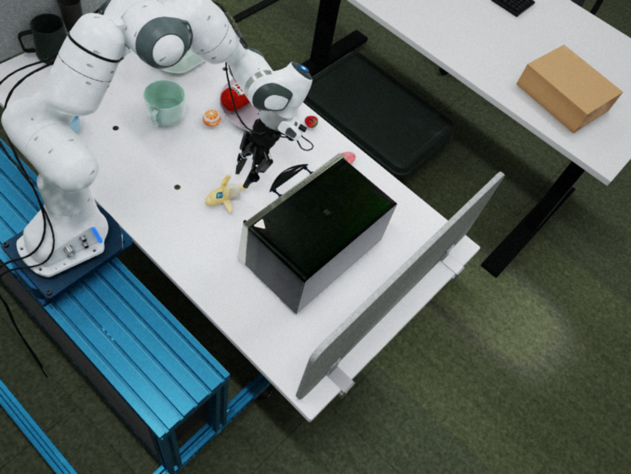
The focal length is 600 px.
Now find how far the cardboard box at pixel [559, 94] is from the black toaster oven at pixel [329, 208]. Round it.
3 ft or so.

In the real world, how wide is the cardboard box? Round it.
Probably around 1 ft.

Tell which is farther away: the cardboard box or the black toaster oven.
The cardboard box is further away.

